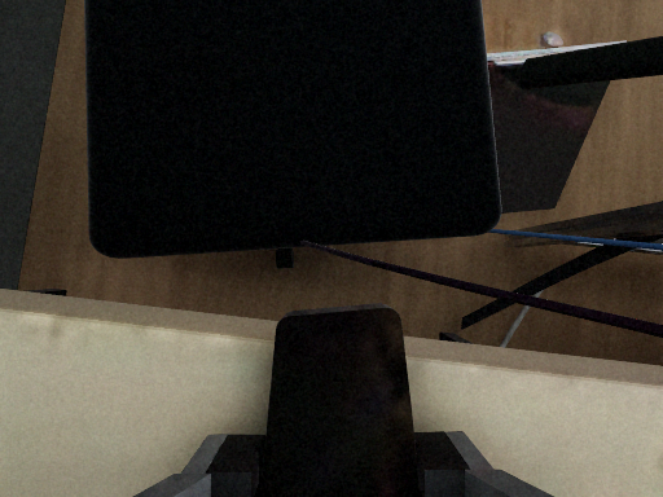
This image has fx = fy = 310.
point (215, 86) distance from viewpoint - 37.5 centimetres.
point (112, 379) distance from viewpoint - 9.1 centimetres.
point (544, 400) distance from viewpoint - 9.1 centimetres.
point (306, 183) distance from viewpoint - 36.8 centimetres.
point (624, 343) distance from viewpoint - 80.2 centimetres.
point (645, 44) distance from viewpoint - 29.0 centimetres.
